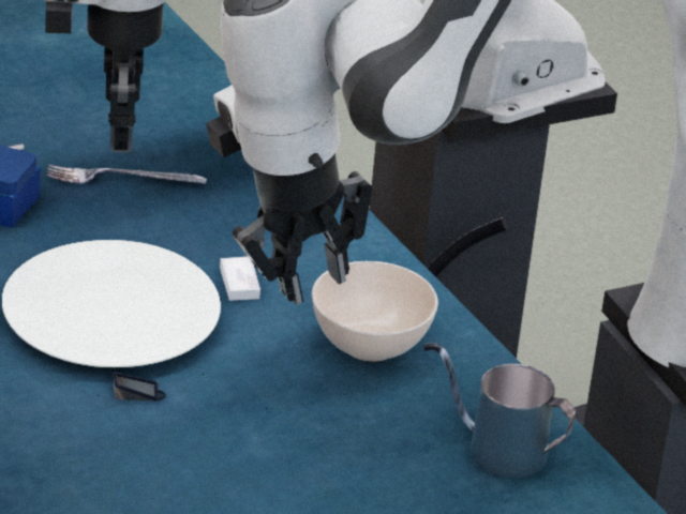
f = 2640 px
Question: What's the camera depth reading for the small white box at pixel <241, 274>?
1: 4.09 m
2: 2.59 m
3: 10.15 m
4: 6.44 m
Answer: 2

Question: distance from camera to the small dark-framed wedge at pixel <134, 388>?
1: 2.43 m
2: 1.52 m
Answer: 1

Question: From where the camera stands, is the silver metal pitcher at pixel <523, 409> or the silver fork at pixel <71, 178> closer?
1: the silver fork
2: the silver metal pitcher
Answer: 2

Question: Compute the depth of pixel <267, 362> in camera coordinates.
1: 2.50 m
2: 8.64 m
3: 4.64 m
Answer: 1

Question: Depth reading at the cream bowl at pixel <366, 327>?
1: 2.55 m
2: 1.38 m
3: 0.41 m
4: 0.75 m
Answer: 1

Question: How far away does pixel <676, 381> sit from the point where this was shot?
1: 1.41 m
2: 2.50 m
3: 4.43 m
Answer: 2

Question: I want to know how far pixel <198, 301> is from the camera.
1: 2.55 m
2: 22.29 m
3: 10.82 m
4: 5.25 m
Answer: 1

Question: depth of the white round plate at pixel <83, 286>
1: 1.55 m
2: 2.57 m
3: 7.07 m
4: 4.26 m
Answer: 2

